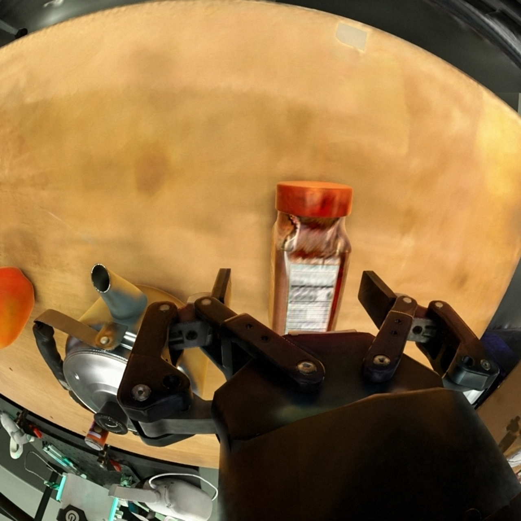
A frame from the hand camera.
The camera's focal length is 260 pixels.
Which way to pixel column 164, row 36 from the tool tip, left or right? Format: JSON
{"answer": "left"}
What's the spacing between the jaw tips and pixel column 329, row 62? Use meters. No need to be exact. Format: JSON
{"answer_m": 0.14}
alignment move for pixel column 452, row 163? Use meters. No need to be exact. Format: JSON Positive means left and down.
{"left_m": -0.13, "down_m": -0.09}
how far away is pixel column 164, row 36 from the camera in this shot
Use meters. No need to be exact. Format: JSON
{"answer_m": 0.12}
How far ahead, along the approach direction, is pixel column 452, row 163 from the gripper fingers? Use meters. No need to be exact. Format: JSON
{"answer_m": 0.01}
